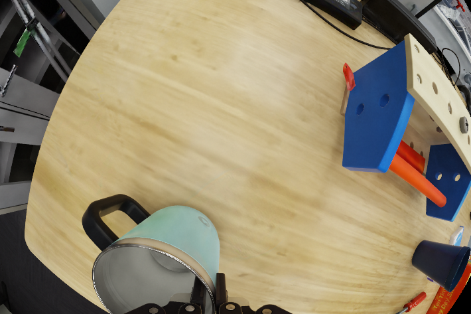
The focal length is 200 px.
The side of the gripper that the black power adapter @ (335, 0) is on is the right.
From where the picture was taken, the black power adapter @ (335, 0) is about 0.209m away.
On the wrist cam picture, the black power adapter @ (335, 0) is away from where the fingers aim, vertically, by 0.330m up.
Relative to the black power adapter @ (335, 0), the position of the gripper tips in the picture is lower.
